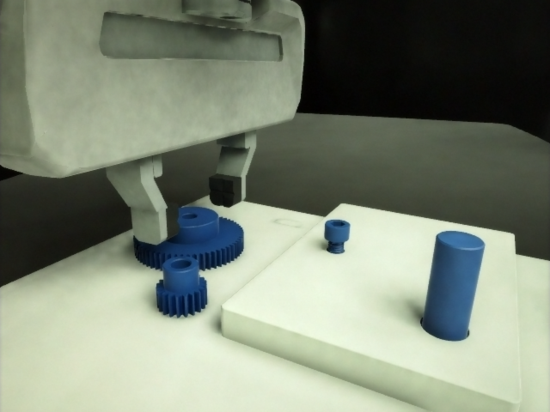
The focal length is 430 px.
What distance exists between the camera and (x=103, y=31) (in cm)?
15.2

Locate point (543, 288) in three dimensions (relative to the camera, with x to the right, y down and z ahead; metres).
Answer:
(0.136, 0.042, 0.219)

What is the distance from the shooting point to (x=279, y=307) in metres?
0.171

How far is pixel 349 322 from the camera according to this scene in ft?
0.535

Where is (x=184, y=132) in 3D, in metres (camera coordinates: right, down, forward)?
(-0.041, -0.033, 0.195)

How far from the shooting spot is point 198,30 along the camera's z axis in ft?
0.650

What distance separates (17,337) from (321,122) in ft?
2.287

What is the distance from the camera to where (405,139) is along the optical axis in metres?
0.658

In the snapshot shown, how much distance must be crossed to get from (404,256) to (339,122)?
2.050 feet

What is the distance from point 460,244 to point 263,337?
3.11 inches

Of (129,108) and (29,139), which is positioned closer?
(29,139)

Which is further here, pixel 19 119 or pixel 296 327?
pixel 296 327

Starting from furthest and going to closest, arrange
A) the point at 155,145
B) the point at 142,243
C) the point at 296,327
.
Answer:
1. the point at 142,243
2. the point at 155,145
3. the point at 296,327

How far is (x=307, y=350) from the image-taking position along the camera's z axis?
0.157 meters

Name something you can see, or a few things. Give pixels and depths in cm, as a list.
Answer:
- small blue gear (184, 295): 18.4 cm
- blue cylinder (458, 256): 14.5 cm

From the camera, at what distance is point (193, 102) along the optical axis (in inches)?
7.81

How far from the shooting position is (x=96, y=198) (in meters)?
0.354

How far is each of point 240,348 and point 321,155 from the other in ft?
1.279
